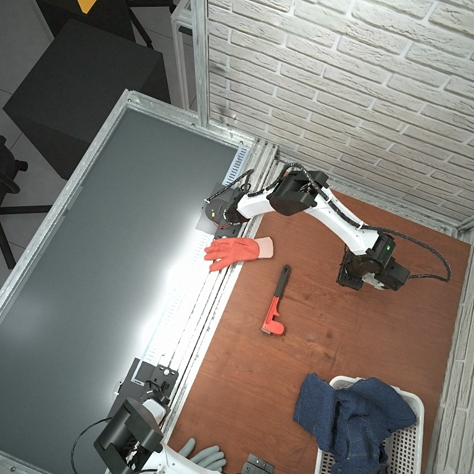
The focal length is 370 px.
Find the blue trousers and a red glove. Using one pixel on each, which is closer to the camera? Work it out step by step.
Blue trousers: at (340, 426), depth ~ 95.2 cm
Red glove: at (258, 249), depth ~ 118.4 cm
Depths: 95.2 < 118.4
Closer: blue trousers
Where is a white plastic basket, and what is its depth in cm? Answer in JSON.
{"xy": [409, 399], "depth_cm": 100.8}
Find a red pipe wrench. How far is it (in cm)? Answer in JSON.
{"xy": [278, 328], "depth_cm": 110.0}
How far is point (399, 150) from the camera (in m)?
1.103
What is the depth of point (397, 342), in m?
1.141
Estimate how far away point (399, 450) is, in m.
1.009
